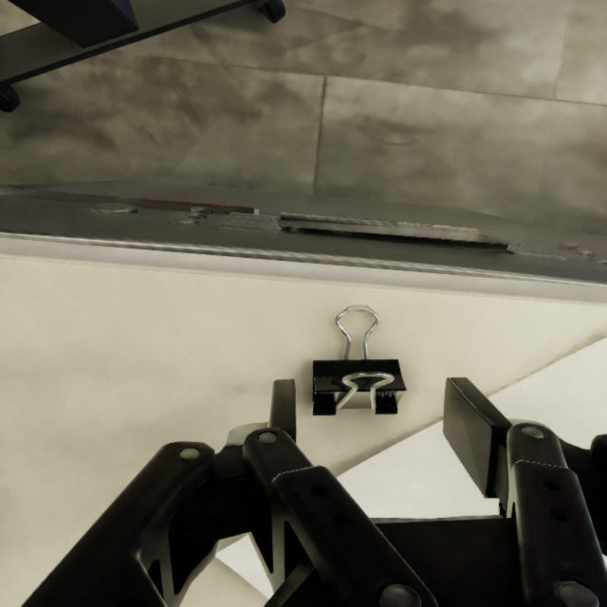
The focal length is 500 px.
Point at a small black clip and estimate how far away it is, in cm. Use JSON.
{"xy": [334, 376], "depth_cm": 18.0}
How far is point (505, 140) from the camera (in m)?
1.005
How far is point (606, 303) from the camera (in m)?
0.190
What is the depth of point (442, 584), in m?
0.081
